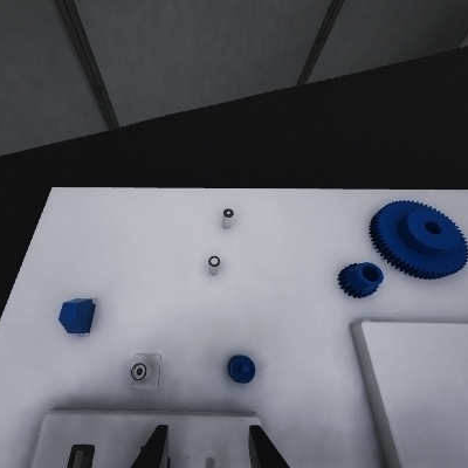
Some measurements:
To face the blue block at <81, 315> head-on, the arm should shift in its camera frame up.
Along the gripper's pointing direction, the blue block at <81, 315> lies ahead of the fingertips by 2 inches.
Reaching the spot at <160, 289> means the fingers travel 1 inch left, 1 inch up and 3 inches forward.
The spot at <121, 252> sits 5 inches from the gripper's fingertips.
Measured sideways from the fingers, the position of the blue block at <81, 315> is 3 inches left.
